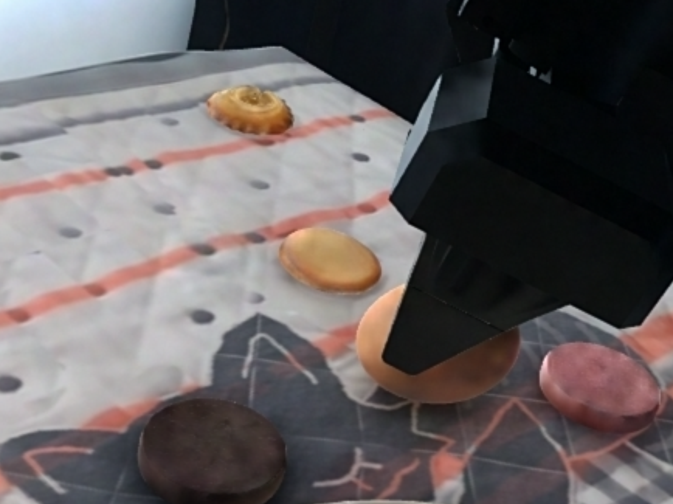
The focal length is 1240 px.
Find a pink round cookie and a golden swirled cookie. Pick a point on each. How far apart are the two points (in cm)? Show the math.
Pink round cookie: at (605, 372), depth ≈ 46.8 cm
Golden swirled cookie: at (230, 109), depth ≈ 59.8 cm
Offset in the image plane ≈ 19.0 cm
Depth offset = 59.8 − 46.8 = 13.0 cm
Straight-line distance = √(offset in the image plane² + depth offset²) = √(19.0² + 13.0²) = 23.0 cm
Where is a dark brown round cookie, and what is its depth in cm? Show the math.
Pixel: (191, 469)
Opposite edges: (138, 456), (286, 456)
Span in the image = 286 − 138 = 148 px
True span ≈ 4.5 cm
Distance from the camera = focal length × true span / span in the image = 1240 × 4.5 / 148 = 37.7 cm
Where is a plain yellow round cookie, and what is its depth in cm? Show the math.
Pixel: (324, 255)
Opposite edges: (280, 244), (379, 277)
Span in the image = √((379 − 280)² + (277 − 244)²) = 104 px
True span ≈ 4.2 cm
Distance from the camera = focal length × true span / span in the image = 1240 × 4.2 / 104 = 50.1 cm
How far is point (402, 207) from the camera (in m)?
0.260
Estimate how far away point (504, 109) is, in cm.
26.0
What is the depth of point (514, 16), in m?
0.304
